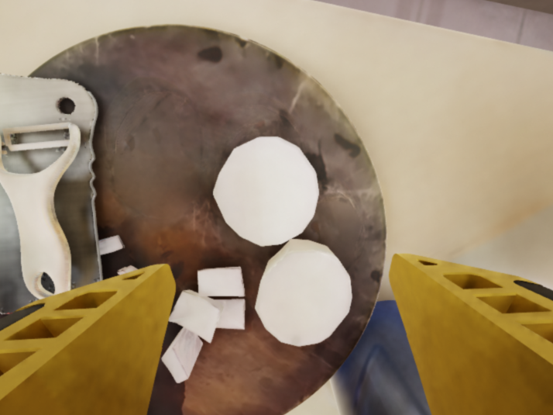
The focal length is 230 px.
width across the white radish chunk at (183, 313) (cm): 3
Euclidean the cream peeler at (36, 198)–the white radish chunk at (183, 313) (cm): 12
